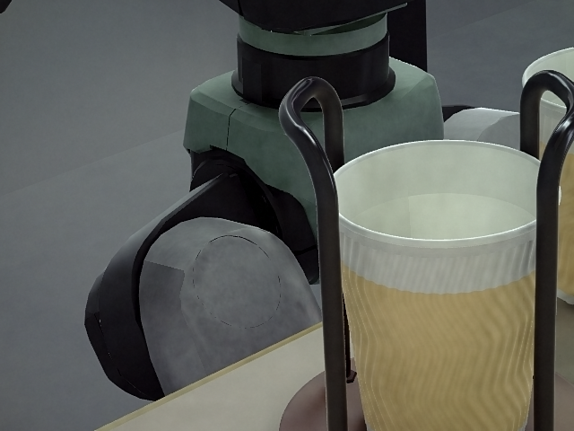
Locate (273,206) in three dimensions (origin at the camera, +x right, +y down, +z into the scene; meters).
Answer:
(-0.007, -0.005, 0.901)

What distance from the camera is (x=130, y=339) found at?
86.0 cm

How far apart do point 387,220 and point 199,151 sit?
41.4 centimetres

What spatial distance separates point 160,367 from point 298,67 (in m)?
0.18

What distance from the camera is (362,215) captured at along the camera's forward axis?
52.2 cm

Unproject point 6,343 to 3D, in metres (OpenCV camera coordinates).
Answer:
(-0.374, 0.171, 2.153)

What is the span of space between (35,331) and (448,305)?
1.75 meters

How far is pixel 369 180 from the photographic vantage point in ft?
1.71

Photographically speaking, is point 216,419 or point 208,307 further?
point 208,307

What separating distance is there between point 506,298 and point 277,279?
381 millimetres

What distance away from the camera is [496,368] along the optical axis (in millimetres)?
491

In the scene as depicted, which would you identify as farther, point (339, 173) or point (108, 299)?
point (108, 299)

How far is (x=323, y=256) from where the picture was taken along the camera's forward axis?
46.5 centimetres

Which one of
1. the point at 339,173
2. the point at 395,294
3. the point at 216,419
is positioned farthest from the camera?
the point at 216,419

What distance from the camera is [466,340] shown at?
48.1 cm

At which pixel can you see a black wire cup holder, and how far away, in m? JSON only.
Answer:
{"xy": [338, 406], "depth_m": 0.487}

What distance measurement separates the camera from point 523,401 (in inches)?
20.08

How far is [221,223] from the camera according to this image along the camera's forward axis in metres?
0.87
